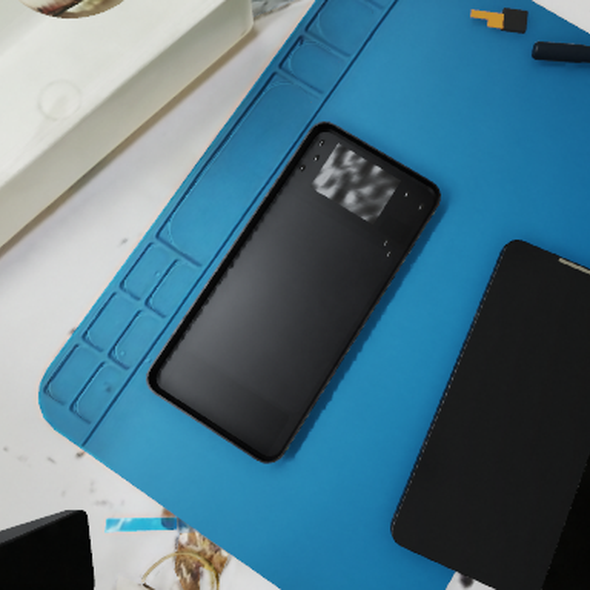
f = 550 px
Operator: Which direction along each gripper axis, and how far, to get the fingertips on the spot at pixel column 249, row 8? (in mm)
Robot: 55 to the left, 136 up, 214 forward
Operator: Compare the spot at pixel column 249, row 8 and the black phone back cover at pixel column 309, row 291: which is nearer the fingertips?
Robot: black phone back cover
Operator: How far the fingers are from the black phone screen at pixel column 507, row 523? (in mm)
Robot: 178
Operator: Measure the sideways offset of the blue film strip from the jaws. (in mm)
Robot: 112 to the left
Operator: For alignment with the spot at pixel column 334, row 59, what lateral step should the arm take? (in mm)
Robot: 15 to the left
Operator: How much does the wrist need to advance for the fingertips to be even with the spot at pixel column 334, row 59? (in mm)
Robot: 226
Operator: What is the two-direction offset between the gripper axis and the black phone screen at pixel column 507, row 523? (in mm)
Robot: 62 to the right, 91 down
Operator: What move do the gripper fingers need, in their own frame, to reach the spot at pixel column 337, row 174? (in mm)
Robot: 13 to the left, 58 up, 200 forward
